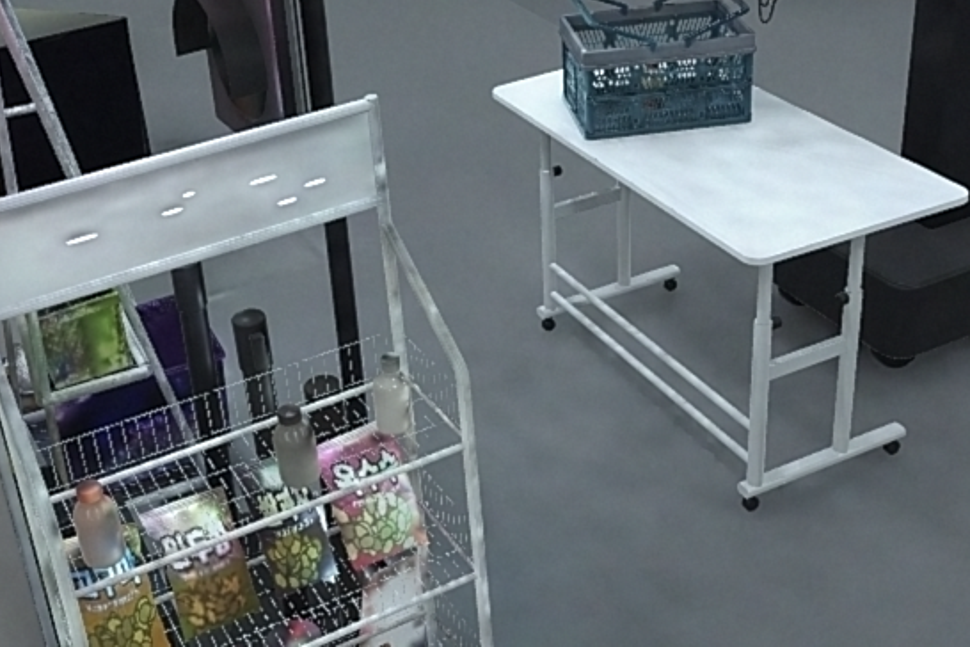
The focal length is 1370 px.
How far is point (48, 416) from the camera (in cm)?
323.1
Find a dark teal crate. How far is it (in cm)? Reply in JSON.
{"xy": [706, 105], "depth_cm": 348.1}
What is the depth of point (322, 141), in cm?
219.3
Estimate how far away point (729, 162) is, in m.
3.312
